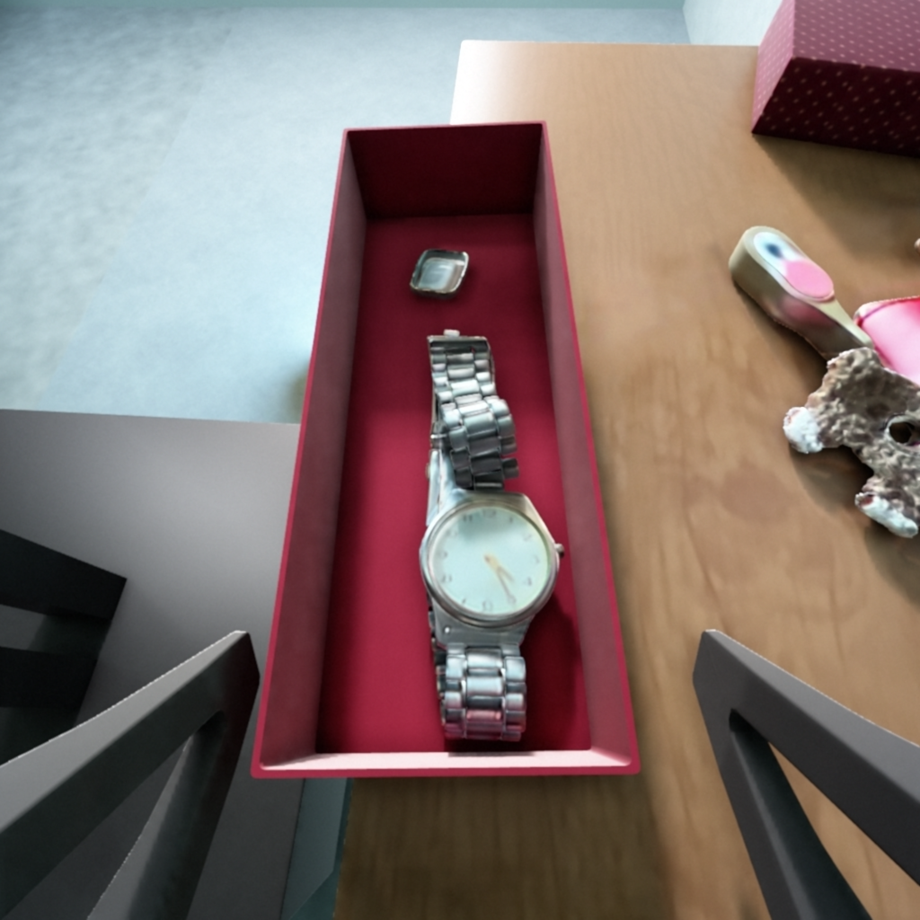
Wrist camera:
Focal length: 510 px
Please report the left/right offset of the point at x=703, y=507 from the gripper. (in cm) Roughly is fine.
6 right
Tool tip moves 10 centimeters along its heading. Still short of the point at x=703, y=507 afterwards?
No.
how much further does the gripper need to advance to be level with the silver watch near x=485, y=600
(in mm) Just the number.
13
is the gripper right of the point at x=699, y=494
No.
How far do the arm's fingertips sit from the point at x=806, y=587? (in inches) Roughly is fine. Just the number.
3
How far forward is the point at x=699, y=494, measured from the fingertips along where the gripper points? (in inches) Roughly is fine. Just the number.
2
